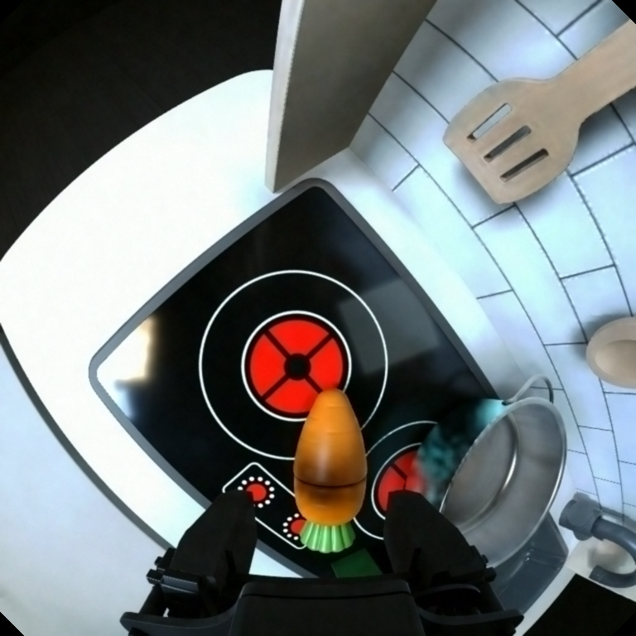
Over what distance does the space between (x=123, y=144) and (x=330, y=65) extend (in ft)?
0.51

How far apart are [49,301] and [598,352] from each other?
310 mm

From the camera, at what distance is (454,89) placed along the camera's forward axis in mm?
101

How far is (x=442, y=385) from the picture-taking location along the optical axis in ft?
0.59

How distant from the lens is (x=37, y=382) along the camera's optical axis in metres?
0.13

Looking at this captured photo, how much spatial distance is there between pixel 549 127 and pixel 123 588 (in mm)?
533

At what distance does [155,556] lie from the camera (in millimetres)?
226

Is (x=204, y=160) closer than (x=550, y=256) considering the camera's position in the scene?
No

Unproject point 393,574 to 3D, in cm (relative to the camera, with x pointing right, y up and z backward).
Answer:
(2.1, -7.2, -6.0)

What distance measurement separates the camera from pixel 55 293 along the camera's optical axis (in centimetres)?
13.4

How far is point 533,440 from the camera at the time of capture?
17.1cm

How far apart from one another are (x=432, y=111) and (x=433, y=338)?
13.5cm

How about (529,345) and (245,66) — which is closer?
(529,345)

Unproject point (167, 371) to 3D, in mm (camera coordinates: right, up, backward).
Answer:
(-81, -29, -145)

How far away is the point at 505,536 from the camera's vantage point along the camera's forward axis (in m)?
0.14

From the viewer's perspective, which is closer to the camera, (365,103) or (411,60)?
(411,60)

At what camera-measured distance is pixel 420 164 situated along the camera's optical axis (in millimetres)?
154
